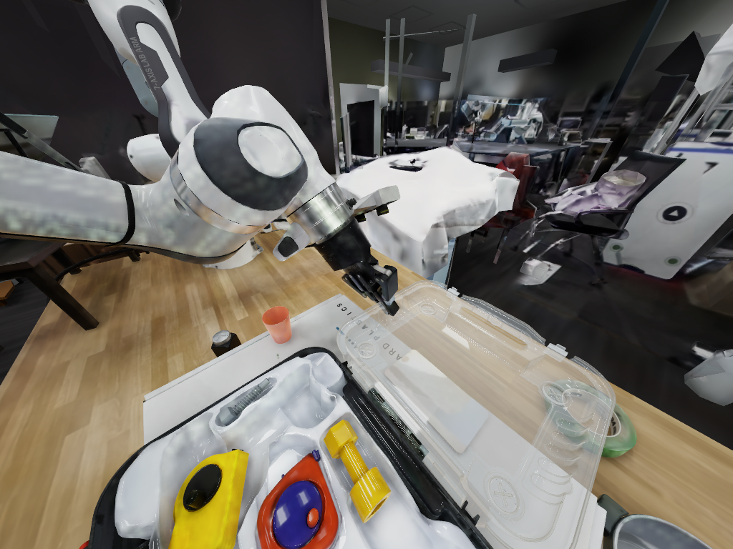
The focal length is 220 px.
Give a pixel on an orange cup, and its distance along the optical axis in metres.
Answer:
(280, 316), 0.365 metres

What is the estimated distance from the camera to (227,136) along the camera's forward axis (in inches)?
6.79

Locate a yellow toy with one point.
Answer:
[343,445]

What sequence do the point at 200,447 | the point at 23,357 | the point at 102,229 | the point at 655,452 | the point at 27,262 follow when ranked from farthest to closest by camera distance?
the point at 23,357
the point at 27,262
the point at 655,452
the point at 200,447
the point at 102,229

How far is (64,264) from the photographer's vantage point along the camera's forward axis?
28.00 inches

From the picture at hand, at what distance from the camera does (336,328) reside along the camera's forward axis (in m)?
0.382

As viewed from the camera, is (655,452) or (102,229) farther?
(655,452)

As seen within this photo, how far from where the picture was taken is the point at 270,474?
0.658 ft

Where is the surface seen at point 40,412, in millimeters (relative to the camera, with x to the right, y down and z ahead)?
(-569, 242, 381)

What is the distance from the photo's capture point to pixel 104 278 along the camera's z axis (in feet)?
2.337

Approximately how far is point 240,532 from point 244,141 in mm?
303

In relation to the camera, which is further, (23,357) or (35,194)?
(23,357)

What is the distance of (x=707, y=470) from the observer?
1.007 feet

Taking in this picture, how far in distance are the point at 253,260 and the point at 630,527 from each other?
957mm

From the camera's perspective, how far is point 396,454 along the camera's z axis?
0.212 m

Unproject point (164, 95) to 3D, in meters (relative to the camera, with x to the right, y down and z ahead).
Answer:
(-0.329, -0.292, 0.355)

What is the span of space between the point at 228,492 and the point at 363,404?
5.26 inches

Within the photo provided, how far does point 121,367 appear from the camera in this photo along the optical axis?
45.1 centimetres

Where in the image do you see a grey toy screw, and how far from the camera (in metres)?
(229, 416), 0.224 metres

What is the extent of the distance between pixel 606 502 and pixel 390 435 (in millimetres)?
255
